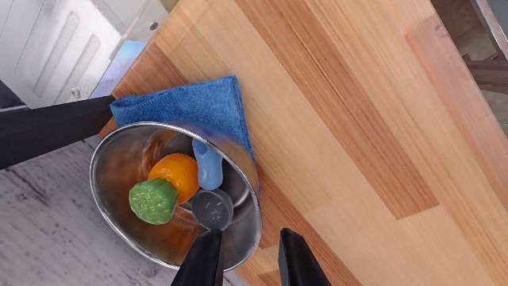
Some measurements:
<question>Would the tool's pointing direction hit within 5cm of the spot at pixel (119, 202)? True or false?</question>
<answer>False</answer>
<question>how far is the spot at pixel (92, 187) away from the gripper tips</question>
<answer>11.1cm</answer>
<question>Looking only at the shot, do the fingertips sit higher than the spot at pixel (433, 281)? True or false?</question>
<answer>True</answer>
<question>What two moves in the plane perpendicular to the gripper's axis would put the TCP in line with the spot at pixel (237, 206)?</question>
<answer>Left 1.3cm, down 2.7cm</answer>
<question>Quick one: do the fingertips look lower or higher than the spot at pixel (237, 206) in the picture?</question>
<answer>Lower</answer>
